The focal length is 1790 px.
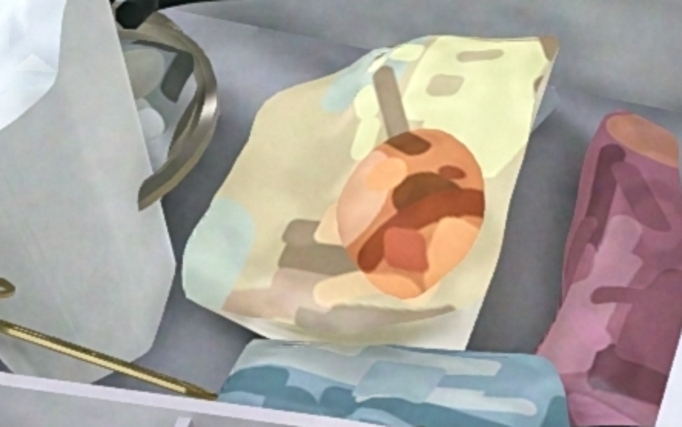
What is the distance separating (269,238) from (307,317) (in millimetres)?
12

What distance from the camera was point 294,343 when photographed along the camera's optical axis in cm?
21.4

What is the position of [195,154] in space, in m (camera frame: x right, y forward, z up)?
(-0.018, 0.225, 0.007)

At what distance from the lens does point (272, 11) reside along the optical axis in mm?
263

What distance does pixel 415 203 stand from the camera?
204 millimetres

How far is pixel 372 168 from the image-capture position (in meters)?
0.21

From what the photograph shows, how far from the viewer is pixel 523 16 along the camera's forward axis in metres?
0.24

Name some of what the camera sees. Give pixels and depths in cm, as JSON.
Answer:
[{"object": "pale yellow packet", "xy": [417, 200], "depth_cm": 20.4}]

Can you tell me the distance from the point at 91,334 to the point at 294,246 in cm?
3.2

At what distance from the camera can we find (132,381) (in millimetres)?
232

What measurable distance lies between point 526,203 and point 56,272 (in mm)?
67

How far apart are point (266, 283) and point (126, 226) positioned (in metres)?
0.02

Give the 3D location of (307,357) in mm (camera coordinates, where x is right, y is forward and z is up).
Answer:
(-4, 206, -17)

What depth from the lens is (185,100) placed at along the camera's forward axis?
0.24 m

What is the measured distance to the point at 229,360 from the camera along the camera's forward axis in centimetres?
23.2
